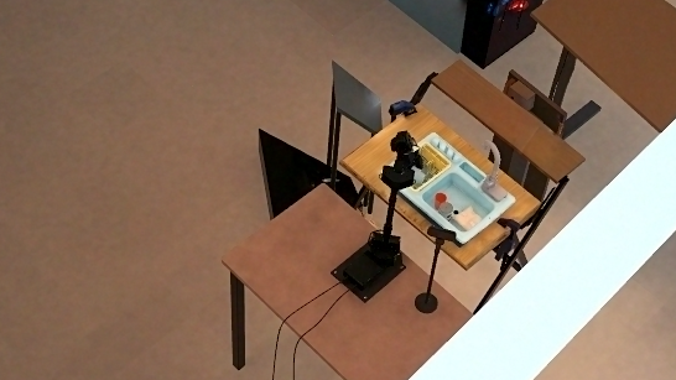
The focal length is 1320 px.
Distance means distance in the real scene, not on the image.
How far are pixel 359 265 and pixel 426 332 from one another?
31.1 cm

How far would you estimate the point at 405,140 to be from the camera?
433.9 centimetres

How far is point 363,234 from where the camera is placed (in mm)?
4427

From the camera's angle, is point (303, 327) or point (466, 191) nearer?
point (303, 327)

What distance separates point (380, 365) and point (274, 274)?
47.6cm

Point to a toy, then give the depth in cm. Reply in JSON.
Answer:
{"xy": [455, 182], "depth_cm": 450.1}

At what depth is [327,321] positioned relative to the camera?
4.223 m

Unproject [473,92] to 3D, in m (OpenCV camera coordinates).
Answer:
(0.483, -0.349, 4.690)

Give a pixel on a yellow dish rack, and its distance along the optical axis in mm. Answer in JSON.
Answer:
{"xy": [438, 162], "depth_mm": 4494}

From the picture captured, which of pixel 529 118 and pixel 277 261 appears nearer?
pixel 277 261

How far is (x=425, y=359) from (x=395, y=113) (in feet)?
3.132

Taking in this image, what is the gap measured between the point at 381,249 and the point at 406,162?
0.325m

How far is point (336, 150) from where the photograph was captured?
502.5cm

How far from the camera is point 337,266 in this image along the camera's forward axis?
170.60 inches

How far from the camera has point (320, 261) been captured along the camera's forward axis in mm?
4354

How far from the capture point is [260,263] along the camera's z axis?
433.9 cm

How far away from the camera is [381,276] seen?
4.324 metres

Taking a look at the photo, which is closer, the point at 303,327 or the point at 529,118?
the point at 303,327

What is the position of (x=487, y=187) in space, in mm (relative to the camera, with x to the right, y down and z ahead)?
(500, -8, 4409)
